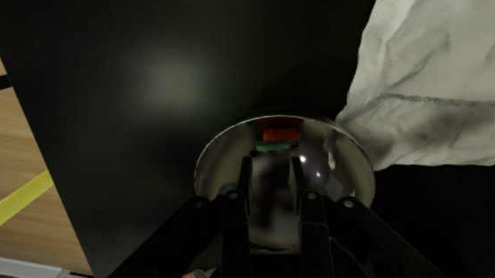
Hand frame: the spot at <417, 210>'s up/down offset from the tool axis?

79 mm down

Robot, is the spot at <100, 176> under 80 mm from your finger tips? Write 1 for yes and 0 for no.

0

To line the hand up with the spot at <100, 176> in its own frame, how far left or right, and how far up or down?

189 mm to the left, then 55 mm down

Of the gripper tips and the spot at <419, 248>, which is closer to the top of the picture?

the gripper tips

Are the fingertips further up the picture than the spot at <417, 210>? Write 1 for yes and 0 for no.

1

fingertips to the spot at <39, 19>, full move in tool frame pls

180 mm to the left, then 104 mm up, then 46 mm forward

